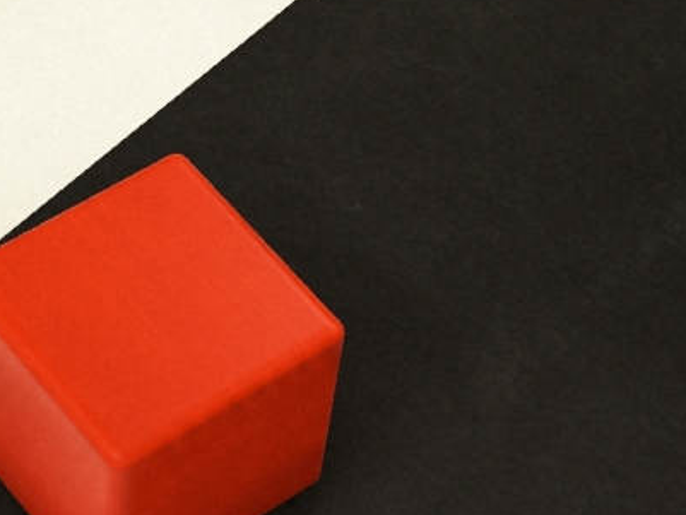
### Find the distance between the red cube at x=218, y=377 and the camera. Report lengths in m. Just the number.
0.428

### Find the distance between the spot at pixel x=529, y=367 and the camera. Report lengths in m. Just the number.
0.497

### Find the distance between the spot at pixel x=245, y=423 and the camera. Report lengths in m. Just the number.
0.436

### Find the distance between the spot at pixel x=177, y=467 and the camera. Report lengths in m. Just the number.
0.430

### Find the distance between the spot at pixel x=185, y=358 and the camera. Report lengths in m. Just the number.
0.430

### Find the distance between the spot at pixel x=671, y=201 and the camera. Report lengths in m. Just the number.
0.526

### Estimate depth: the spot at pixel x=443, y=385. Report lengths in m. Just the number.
0.493

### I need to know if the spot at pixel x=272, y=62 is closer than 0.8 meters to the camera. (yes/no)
Yes

